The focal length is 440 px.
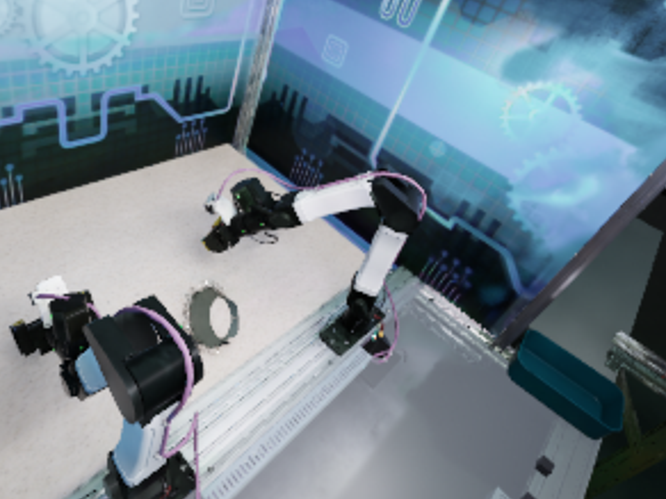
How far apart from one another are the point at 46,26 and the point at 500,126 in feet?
3.473

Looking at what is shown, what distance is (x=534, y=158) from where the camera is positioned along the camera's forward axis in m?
1.085

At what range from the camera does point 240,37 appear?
1284mm

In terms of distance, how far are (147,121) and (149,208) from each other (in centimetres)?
26.4

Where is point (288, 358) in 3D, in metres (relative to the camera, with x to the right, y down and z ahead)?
(-0.120, 0.233, 1.045)

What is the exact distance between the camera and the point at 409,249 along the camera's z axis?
54.54 inches

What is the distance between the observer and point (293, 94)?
1397mm

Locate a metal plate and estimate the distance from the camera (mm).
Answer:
[204, 333], 994 mm

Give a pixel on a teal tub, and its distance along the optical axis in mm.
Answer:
(598, 415), 1270 mm

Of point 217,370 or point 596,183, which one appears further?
point 596,183

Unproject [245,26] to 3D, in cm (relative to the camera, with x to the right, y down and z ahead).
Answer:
(-28.6, -70.6, 126.8)

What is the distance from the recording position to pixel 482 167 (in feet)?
3.804

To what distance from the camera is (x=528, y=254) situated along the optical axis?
1.191 m

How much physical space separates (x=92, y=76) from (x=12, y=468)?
2.762 feet

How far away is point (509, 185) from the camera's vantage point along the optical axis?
1143mm

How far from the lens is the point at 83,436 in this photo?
770 mm

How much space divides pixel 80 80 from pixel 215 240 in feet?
1.715

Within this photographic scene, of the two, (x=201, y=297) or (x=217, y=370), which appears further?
(x=201, y=297)
